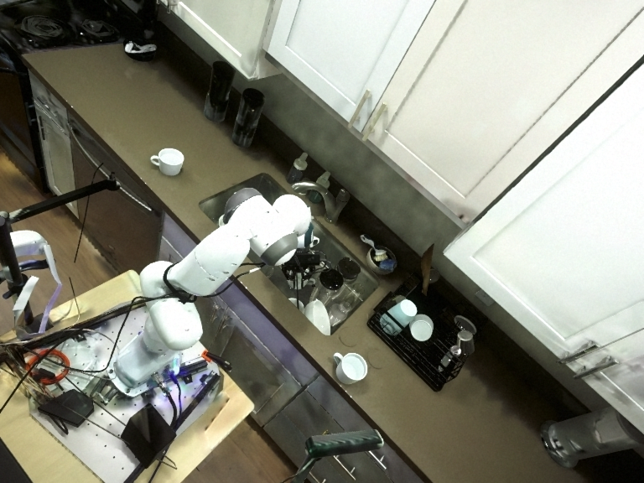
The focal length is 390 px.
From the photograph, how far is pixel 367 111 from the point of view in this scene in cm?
114.1

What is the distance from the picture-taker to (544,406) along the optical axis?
157.4cm

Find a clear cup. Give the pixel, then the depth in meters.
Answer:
(467,340), 1.304 meters

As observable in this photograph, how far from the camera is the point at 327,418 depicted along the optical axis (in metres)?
1.461

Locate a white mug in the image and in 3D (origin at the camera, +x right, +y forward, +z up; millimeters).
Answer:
[165,156], at (-612, 1543, 333)

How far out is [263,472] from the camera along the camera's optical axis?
1881mm

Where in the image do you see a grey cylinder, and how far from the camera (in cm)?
[612, 435], 126.9 cm

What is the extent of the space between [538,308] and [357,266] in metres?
0.702

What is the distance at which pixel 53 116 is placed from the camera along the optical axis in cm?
175.4

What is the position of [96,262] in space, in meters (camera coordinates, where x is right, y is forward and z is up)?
(-1.247, 2.183, -0.118)

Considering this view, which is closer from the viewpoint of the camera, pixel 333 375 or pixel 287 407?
pixel 333 375

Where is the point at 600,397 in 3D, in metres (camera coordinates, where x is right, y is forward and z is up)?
(1.042, 1.473, -0.585)

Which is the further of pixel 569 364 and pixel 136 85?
pixel 136 85

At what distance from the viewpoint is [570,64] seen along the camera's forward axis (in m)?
0.815

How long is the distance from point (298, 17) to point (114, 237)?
1.414 meters

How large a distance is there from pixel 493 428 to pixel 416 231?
2.568ft

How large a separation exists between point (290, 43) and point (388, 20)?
1.113 ft

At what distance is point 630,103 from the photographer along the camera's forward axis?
77.9cm

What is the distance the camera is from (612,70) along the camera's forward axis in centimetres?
77.4
